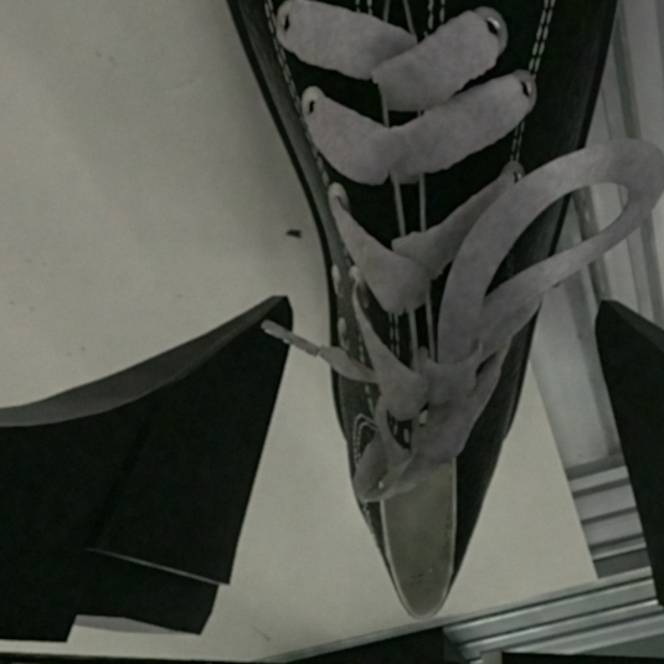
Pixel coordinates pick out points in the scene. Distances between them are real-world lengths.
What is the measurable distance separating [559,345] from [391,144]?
0.176 m

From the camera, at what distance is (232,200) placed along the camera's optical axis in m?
0.166

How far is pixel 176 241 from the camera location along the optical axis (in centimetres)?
17.9

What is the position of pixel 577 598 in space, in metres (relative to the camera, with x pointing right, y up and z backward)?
(0.160, -0.166, -0.339)

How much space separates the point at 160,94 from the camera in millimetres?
146

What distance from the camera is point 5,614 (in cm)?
7.3

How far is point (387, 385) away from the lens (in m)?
0.092

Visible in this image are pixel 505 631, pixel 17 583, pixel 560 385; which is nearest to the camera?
pixel 17 583

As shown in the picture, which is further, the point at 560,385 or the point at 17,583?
the point at 560,385

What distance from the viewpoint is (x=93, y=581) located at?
88 mm

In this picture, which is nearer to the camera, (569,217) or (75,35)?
(75,35)

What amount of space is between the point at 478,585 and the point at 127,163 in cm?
29.8

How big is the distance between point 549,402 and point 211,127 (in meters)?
0.196

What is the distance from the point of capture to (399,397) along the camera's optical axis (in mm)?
90

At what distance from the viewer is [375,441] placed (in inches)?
4.60

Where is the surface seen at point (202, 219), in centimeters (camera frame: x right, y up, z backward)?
(-3.9, 3.8, -17.2)

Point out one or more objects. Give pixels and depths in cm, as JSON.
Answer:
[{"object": "black shoe", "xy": [442, 391], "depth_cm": 8.8}]

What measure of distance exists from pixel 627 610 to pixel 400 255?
14.77 inches
